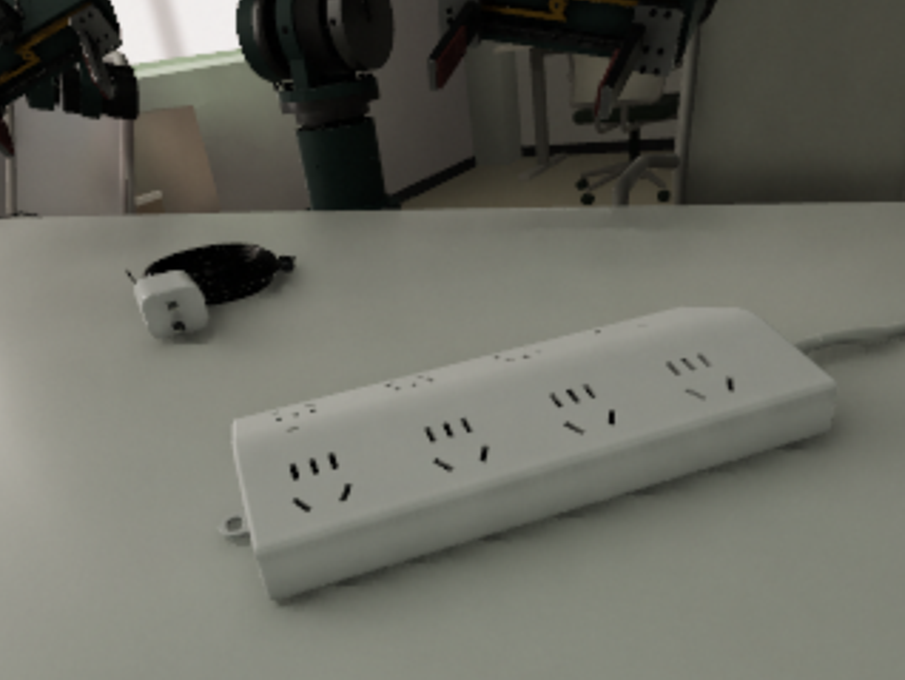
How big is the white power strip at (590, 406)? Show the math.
Real size ≈ 21.3 cm
Endpoints: (225, 519), (793, 345)
Size in pixels = sqrt((793 - 225)^2 + (519 - 345)^2) = 594 px
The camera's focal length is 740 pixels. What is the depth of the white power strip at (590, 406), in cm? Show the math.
Depth = focal length * real size / size in pixels = 740 * 21.3 / 594 = 26.5 cm
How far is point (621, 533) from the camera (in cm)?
23.2
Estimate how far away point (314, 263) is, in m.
0.566
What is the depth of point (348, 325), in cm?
43.3
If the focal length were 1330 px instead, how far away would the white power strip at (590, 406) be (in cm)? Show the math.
Depth = focal length * real size / size in pixels = 1330 * 21.3 / 594 = 47.7 cm
